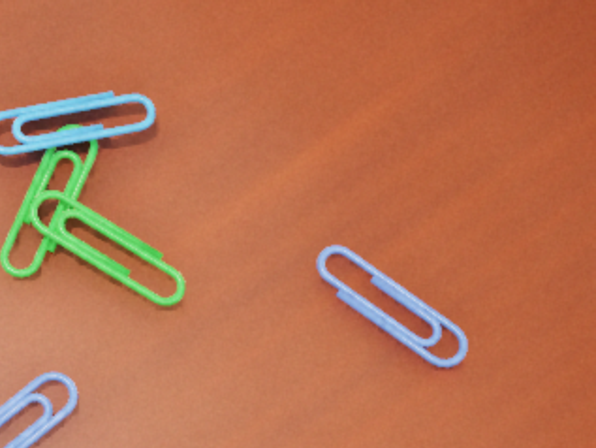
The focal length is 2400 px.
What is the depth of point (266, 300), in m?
0.381
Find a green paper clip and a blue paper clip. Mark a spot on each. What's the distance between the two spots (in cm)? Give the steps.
Green paper clip: pixel (44, 170), depth ≈ 38.3 cm
Blue paper clip: pixel (360, 305), depth ≈ 37.9 cm
Difference in the image plane ≈ 5.4 cm
Depth difference = 38.3 - 37.9 = 0.4 cm
Straight-line distance = √(difference in the image plane² + depth difference²) = √(5.4² + 0.4²) = 5.4 cm
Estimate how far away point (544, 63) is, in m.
0.398
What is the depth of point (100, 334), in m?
0.378
